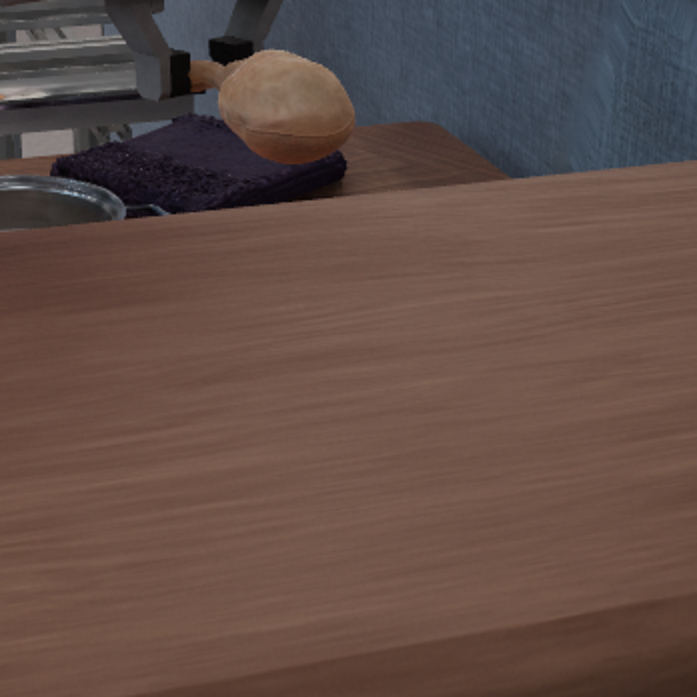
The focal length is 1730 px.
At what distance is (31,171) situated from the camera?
866 millimetres

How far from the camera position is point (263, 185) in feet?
2.657

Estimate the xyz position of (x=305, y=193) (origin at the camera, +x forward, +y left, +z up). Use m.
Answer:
(0.837, 0.021, 0.075)

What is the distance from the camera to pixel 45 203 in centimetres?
76.6

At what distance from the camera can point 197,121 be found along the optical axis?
0.887m

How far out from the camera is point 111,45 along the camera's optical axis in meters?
1.058

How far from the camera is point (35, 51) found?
3.422 feet

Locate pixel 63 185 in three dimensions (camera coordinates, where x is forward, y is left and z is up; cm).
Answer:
(76.4, 12.7, 7.3)

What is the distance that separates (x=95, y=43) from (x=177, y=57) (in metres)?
0.419

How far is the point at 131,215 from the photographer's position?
80.6 cm

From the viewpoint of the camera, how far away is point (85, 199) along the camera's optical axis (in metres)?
0.756

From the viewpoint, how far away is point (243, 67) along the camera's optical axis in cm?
61.3

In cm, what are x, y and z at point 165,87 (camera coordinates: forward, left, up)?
(65.7, 7.0, 10.0)
